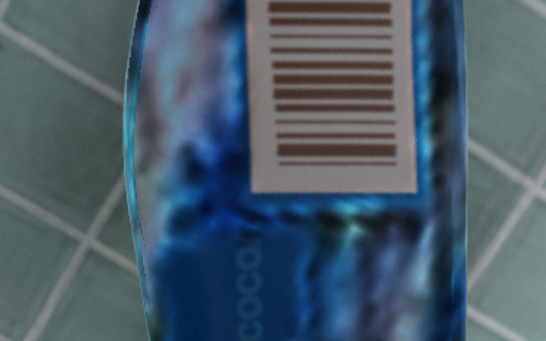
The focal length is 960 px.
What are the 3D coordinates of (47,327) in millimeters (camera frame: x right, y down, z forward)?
(-62, 43, 269)

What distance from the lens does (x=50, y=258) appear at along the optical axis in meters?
0.265

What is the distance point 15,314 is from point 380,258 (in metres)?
0.142

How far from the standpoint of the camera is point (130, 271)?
26.4 centimetres

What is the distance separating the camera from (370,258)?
0.524ft

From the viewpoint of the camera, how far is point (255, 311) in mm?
164

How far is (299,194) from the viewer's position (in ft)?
0.518

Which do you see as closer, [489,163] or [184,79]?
[184,79]

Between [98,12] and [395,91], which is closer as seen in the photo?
[395,91]

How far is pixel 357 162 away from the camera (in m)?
0.156

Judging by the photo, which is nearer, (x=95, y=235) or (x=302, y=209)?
(x=302, y=209)

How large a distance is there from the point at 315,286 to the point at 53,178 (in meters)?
0.120

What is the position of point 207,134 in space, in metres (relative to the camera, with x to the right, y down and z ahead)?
(-0.011, -0.006, 0.157)

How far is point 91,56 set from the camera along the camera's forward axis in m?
0.253

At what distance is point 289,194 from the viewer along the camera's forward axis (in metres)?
0.158

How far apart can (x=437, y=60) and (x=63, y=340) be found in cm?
15.7

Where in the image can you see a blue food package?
(296,70)

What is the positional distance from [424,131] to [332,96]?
16mm
